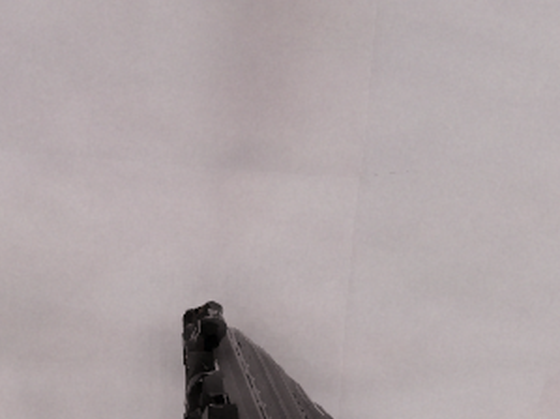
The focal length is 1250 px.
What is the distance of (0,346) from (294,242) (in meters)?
0.030

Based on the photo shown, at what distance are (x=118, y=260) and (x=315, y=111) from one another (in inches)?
0.89

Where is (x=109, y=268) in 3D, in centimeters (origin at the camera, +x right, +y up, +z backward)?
(-1.5, -0.5, -10.9)

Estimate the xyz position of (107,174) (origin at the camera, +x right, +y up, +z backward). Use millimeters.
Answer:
(-14, 3, -104)

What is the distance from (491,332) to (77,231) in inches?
1.51

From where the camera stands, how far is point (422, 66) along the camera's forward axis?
99 mm

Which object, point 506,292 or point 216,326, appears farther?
point 506,292

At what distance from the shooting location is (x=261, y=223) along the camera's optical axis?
10.5 centimetres

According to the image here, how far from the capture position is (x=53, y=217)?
4.20 inches

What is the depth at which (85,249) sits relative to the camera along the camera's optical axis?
108 mm

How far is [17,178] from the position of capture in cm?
10.5

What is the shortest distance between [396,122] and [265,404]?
0.032 meters

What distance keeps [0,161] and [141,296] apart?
0.69 inches

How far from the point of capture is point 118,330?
0.112 metres

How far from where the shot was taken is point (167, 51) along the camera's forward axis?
9.9 centimetres

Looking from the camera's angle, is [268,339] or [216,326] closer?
[216,326]

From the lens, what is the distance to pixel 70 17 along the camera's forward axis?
0.098 m

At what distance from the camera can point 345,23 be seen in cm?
9.6

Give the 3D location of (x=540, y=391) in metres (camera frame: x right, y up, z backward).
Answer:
(0.024, -0.017, -0.119)

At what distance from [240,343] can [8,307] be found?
1.15 inches
